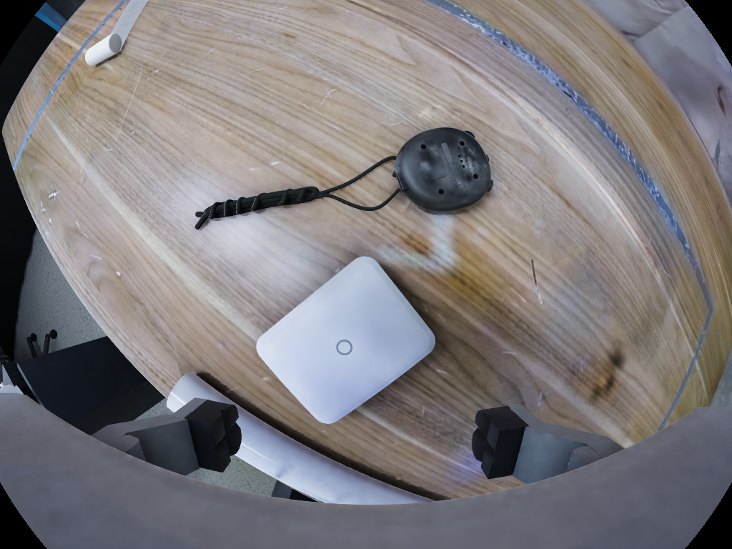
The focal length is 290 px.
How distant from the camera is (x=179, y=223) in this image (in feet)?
0.651

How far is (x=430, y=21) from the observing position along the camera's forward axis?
19.9 centimetres

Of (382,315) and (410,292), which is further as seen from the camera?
(410,292)

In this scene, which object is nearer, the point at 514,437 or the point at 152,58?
the point at 514,437

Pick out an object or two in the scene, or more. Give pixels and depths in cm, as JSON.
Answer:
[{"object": "white box", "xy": [349, 344], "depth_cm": 17.7}, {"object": "black stopwatch", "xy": [422, 175], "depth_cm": 18.4}]

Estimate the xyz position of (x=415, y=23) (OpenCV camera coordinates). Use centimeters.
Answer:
(4.7, -23.6, 19.9)

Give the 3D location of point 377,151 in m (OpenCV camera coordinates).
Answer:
(0.008, -0.091, 0.202)

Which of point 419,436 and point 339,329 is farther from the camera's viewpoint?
point 419,436

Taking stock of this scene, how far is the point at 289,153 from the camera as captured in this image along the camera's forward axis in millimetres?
200

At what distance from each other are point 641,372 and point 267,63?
0.508m

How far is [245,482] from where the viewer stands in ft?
3.563

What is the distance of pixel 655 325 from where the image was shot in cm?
21.6

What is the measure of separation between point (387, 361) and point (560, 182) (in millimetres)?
210

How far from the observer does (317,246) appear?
0.202 meters

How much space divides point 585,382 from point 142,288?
0.418m

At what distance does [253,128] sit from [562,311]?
0.298 metres

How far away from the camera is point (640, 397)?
0.716 ft

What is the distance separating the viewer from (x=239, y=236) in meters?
0.200
